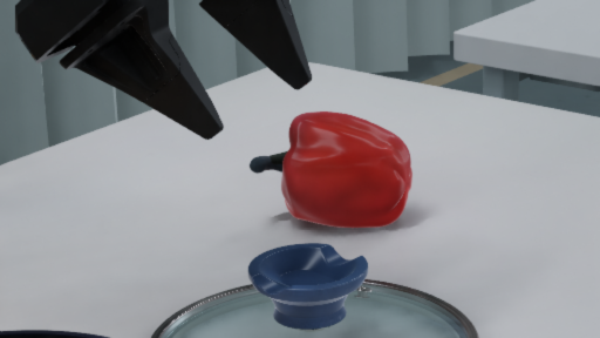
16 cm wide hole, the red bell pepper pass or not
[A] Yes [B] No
A
